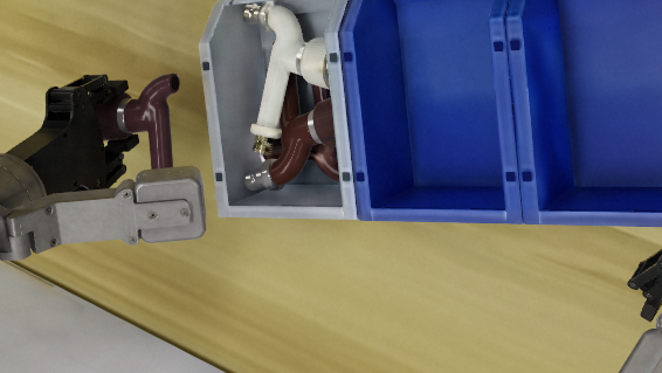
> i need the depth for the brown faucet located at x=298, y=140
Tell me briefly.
0.946m from the camera.
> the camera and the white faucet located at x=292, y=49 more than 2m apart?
No.
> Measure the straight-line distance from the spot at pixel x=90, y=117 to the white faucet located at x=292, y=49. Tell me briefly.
Close to 0.170m.
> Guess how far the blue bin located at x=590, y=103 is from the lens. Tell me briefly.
About 0.879m from the camera.
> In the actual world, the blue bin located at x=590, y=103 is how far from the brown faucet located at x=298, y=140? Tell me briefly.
Around 0.217m, point to point.
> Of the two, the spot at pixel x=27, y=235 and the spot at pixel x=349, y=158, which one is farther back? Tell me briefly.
Probably the spot at pixel x=349, y=158.
